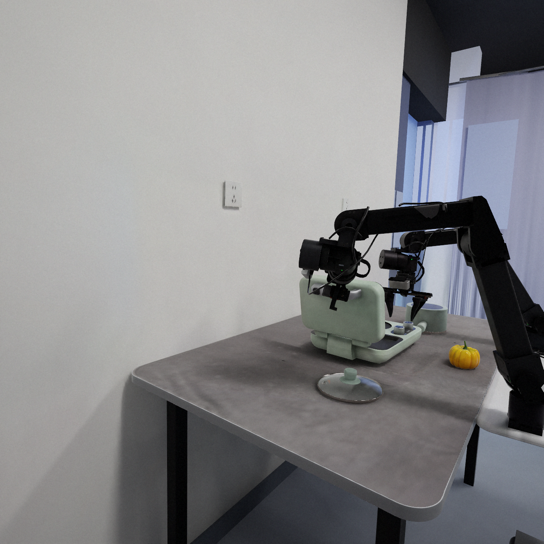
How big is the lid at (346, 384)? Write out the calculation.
Real span ≈ 15.6 cm
Edge pixels: (318, 379), (383, 392)
Span in the image = √((383 − 318)² + (392 − 379)²) = 66 px
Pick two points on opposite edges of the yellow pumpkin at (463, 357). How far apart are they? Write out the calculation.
Real span ≈ 7.3 cm
Edge pixels: (456, 367), (471, 347)
Span in the image = √((471 − 456)² + (367 − 347)²) = 25 px
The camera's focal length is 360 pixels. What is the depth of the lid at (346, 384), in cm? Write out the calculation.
Distance from the camera = focal length × real span / span in the image = 360 × 15.6 / 66 = 85.1 cm
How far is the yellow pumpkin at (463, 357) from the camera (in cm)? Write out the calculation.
Distance from the camera = focal length × real span / span in the image = 360 × 7.3 / 25 = 105.1 cm
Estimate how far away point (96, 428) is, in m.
0.905
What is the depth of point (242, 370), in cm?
98.0
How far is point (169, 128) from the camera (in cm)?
99.6
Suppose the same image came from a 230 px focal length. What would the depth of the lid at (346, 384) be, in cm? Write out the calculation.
Distance from the camera = focal length × real span / span in the image = 230 × 15.6 / 66 = 54.4 cm
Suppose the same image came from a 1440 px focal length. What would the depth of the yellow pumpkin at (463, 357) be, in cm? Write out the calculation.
Distance from the camera = focal length × real span / span in the image = 1440 × 7.3 / 25 = 420.5 cm
